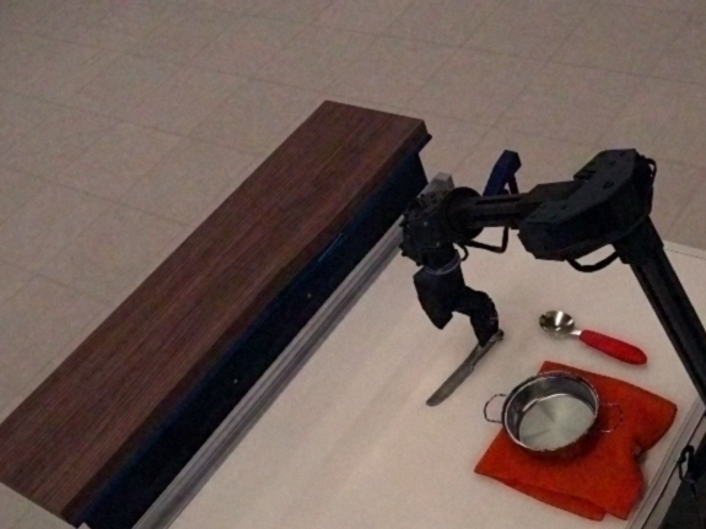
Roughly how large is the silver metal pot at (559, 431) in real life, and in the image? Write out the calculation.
Actual size ≈ 9.7 cm
Opposite edges: (521, 449), (583, 378)
Apparent size = √((583 − 521)² + (449 − 378)²) = 94 px
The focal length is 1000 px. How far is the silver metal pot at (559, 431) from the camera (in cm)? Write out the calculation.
Distance = focal length × actual size ÷ apparent size = 1000 × 9.7 ÷ 94 = 103.2 cm
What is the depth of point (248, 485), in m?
1.078
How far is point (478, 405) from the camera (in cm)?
107.9
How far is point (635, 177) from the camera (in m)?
0.735
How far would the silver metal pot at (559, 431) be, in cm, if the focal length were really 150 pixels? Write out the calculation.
Distance = focal length × actual size ÷ apparent size = 150 × 9.7 ÷ 94 = 15.5 cm
